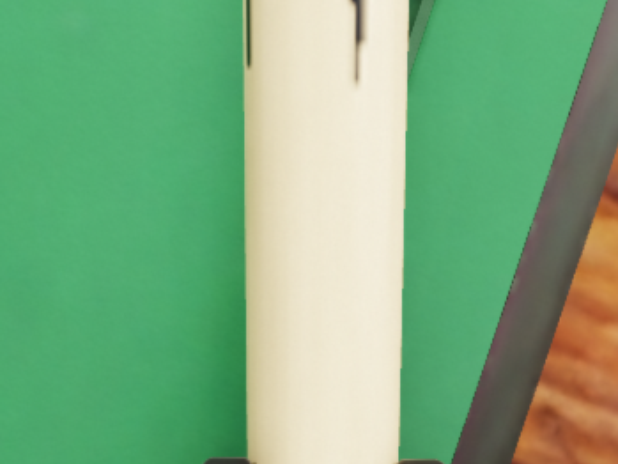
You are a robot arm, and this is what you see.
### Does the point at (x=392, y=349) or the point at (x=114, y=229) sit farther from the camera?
point at (x=114, y=229)

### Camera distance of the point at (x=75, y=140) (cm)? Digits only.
18.2

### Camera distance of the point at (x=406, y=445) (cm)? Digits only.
17.8

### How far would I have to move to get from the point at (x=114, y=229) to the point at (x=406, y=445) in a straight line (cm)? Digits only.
4.7

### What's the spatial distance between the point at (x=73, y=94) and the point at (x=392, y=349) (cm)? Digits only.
7.5

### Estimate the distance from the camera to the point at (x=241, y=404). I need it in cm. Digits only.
18.9

